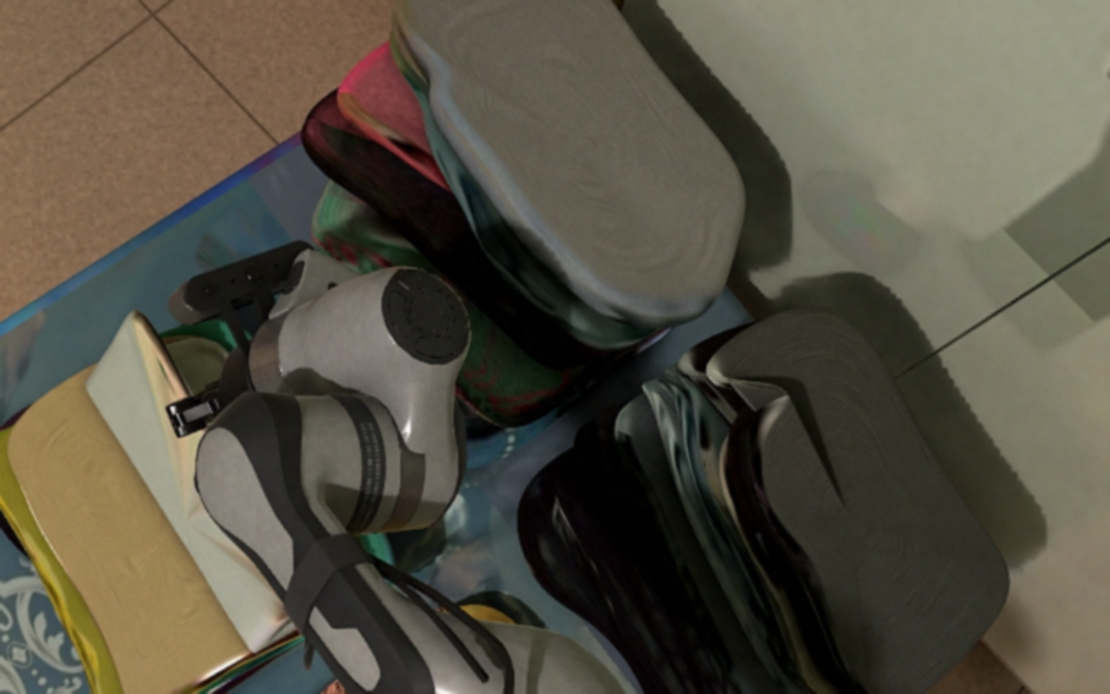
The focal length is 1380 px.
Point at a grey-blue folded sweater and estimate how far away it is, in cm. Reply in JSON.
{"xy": [528, 96], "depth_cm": 116.2}
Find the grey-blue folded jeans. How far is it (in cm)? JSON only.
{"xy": [672, 414], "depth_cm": 119.2}
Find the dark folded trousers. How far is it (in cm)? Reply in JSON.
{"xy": [708, 606], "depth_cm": 120.4}
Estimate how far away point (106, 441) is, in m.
1.263
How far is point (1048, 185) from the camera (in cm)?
104.8
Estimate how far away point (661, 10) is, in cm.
132.6
